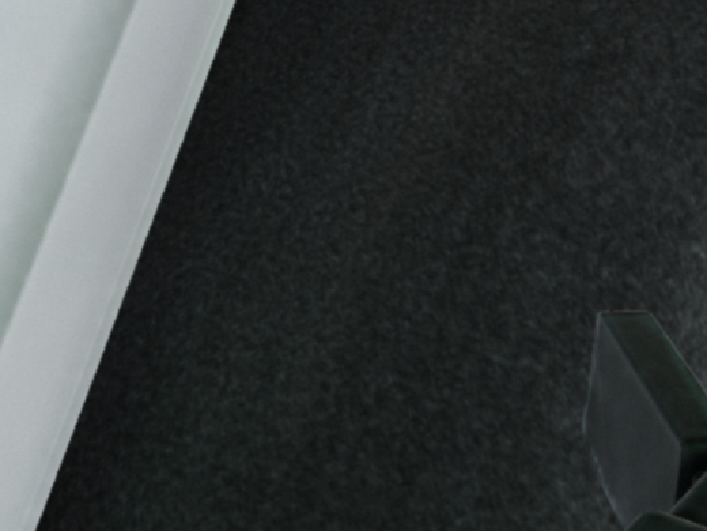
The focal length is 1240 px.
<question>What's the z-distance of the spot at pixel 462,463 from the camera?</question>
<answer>I'd estimate 484mm.</answer>
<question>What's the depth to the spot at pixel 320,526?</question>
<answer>The depth is 468mm.</answer>
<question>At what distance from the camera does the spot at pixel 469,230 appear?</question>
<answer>I'd say 525mm.</answer>
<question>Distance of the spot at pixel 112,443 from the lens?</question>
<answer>That's 496mm.</answer>
